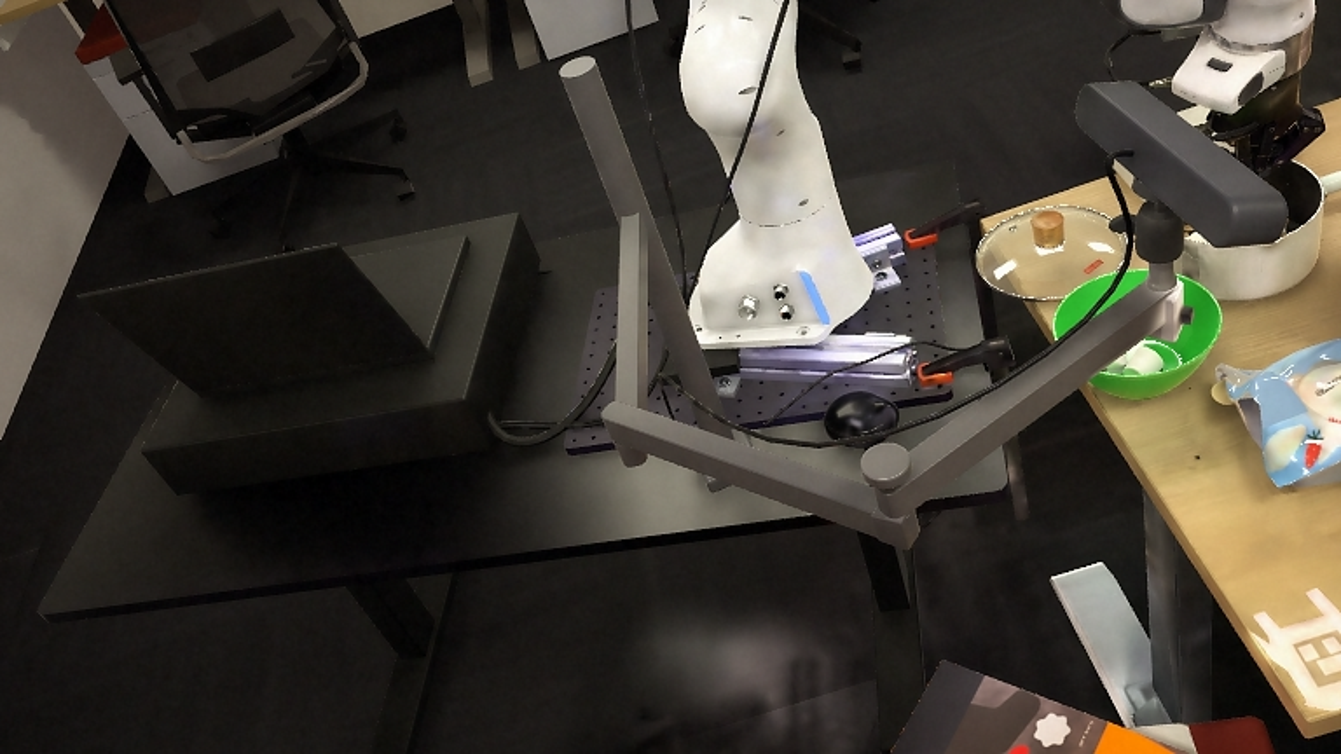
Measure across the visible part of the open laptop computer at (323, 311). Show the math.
Actual span ≈ 39.5 cm
Endpoints: (133, 343), (455, 289)
Apparent span = √((455 - 133)² + (343 - 289)²) = 326 px
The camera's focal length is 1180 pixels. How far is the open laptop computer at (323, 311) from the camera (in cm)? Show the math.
Distance = focal length × actual span / apparent span = 1180 × 39.5 / 326 = 143.0 cm
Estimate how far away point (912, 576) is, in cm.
191.5
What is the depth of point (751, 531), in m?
1.266
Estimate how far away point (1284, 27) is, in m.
1.036
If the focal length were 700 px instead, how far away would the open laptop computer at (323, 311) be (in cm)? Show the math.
Distance = focal length × actual span / apparent span = 700 × 39.5 / 326 = 84.8 cm
